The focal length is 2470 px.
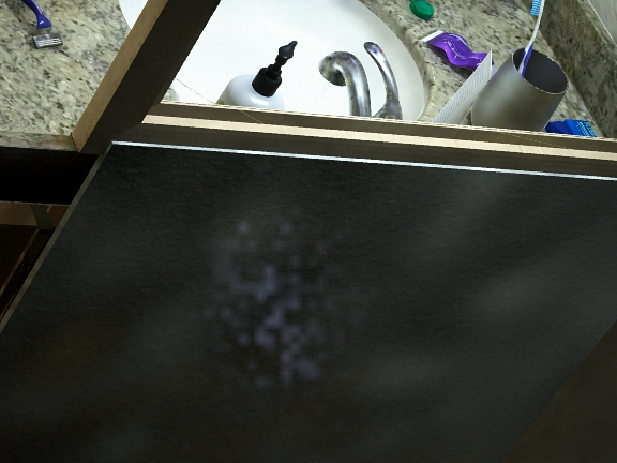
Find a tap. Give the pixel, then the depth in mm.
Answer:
[356, 81], 2755 mm

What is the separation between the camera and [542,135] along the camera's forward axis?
2.732m

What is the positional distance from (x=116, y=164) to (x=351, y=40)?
69.2cm

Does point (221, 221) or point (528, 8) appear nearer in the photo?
point (221, 221)

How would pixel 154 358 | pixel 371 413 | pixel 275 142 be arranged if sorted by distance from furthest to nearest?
pixel 371 413, pixel 154 358, pixel 275 142

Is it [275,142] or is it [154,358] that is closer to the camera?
[275,142]

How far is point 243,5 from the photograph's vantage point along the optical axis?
305.8 cm

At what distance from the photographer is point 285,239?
2.671m

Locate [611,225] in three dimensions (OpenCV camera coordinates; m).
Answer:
(0.356, -0.007, 2.896)

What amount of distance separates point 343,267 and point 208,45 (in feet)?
1.343

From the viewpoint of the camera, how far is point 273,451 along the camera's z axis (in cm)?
300.3

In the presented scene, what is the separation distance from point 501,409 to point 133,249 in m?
0.730

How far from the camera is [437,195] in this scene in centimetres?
271.5

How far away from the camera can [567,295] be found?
9.776ft

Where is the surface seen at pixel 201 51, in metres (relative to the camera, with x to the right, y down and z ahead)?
(-0.130, -0.219, 3.009)

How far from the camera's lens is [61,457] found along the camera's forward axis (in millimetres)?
2836

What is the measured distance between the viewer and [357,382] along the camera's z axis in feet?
9.685

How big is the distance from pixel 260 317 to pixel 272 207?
196 millimetres

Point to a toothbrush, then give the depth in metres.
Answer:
(535, 9), 2.882 metres
